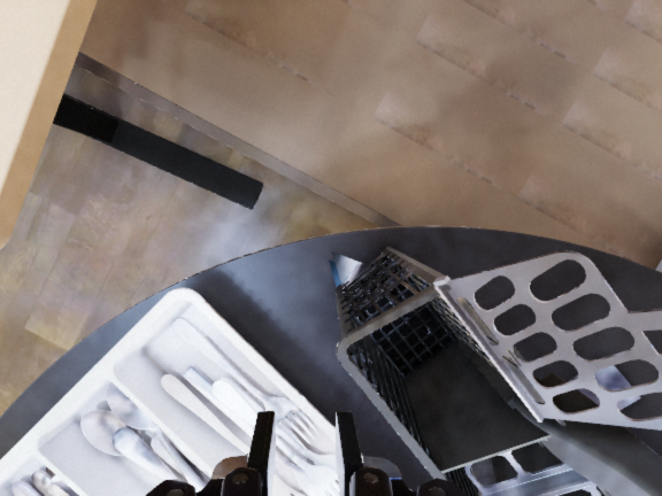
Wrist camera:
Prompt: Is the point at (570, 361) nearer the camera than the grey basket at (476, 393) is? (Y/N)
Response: Y

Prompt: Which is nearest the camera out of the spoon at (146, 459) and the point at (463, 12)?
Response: The spoon at (146, 459) sits closer.

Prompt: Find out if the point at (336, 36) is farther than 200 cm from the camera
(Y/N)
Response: N

